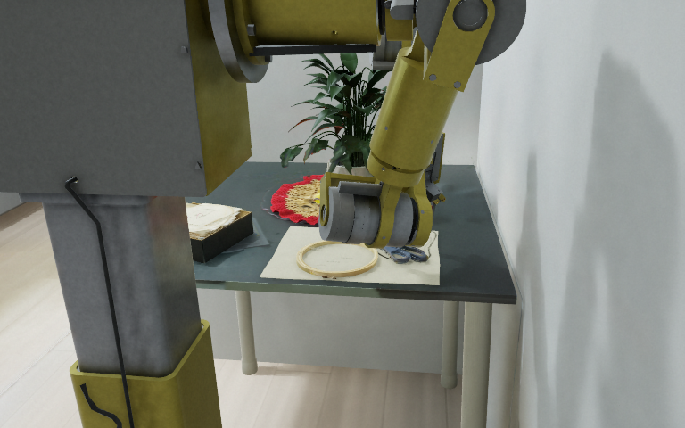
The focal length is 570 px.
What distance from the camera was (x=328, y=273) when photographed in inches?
39.73

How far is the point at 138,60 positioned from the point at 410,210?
1.289 feet

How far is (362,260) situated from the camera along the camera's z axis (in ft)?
3.522

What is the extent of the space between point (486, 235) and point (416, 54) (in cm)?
61.5

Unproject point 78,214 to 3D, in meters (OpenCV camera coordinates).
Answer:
(-0.295, 0.001, 0.633)

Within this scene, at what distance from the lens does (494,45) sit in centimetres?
49.9

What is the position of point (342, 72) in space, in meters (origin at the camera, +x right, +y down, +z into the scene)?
(0.001, -0.308, 1.237)

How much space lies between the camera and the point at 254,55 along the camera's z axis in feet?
1.841

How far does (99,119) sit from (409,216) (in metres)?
0.400

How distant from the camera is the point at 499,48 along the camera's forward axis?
500 mm

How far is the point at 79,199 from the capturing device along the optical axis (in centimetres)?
59.6

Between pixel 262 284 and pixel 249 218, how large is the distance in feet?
0.756

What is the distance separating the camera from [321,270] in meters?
1.018

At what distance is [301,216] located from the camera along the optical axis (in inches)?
50.94

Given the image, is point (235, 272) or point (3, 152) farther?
point (235, 272)

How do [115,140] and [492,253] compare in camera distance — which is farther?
[492,253]

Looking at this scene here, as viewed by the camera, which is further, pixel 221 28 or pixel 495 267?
pixel 495 267
